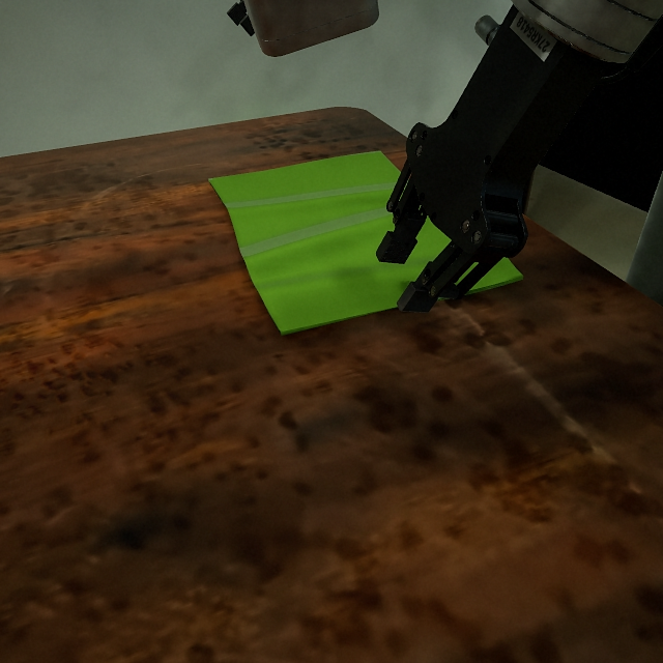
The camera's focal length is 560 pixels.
> Tell me how far it is between the spot at [123, 130] and the spot at [394, 175].
[A] 32.0 centimetres
[B] 314.4 centimetres
[C] 68.5 centimetres
[D] 146.7 centimetres
C
> Range to the spot at [394, 502]?
[A] 24.4 centimetres
[B] 87.2 centimetres
[C] 46.1 centimetres
A
> Quick check: how far is the spot at [625, 312] from the spot at [574, 21]?
[A] 19.6 centimetres
[B] 31.0 centimetres
A
> Can you tell if the spot at [258, 242] is more than 30 centimetres away from the camera?
[A] Yes
[B] No
A
> Say how far the spot at [394, 502] is from the spot at [258, 242].
[A] 15.2 centimetres
[B] 24.1 centimetres
[C] 9.6 centimetres
[D] 38.2 centimetres
B
> Depth of the spot at [394, 175] from the viewer?
[A] 16.4 centimetres
[B] 29.1 centimetres
[C] 9.3 centimetres
[D] 51.4 centimetres
D
> What's the range from the camera to the spot at [148, 105]?
[A] 155.7 centimetres
[B] 380.5 centimetres
[C] 243.4 centimetres
[D] 99.6 centimetres
D
